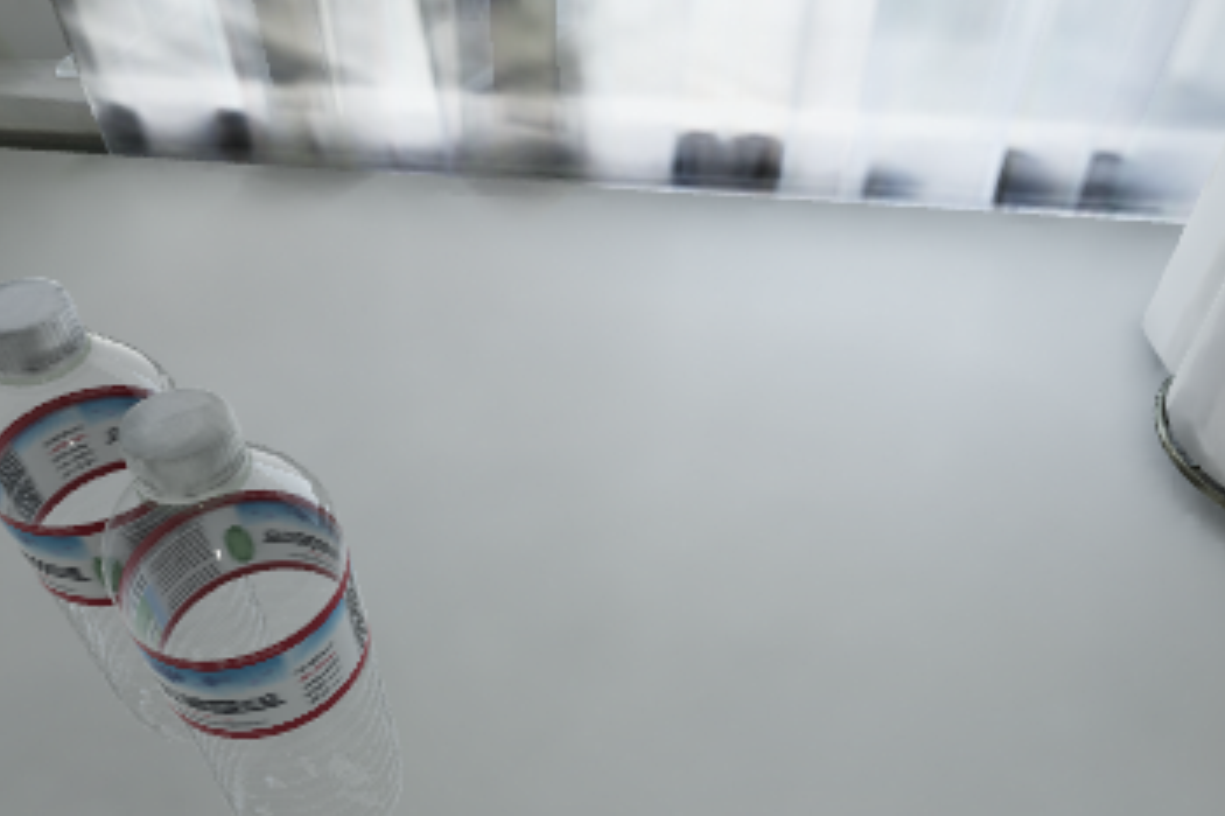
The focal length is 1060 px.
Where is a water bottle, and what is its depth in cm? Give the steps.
Location: (316, 747)
Edge pixels: (164, 694), (367, 626)
Span in the image = sqrt((367 - 164)**2 + (694 - 626)**2) = 214 px
Real span ~ 6.0 cm
Distance = focal length * real span / span in the image = 1060 * 6.0 / 214 = 29.7 cm
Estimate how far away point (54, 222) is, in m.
0.674
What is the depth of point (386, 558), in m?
0.487
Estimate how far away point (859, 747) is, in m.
0.420
